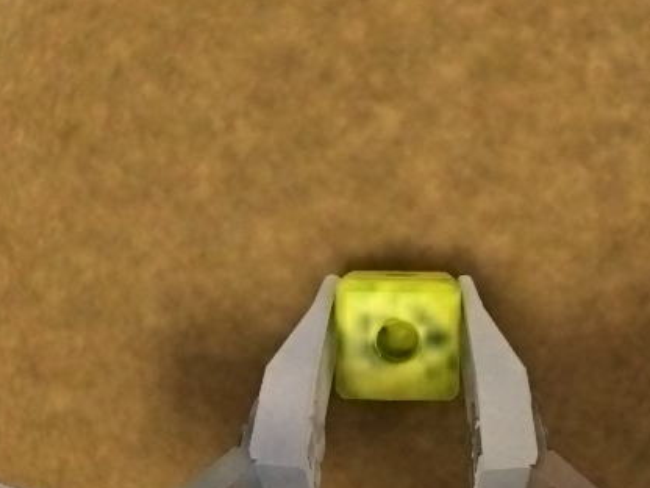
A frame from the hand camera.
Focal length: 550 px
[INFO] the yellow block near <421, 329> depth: 0.145 metres
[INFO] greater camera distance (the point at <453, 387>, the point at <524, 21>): the point at <524, 21>
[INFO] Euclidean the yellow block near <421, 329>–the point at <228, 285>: 0.074 metres
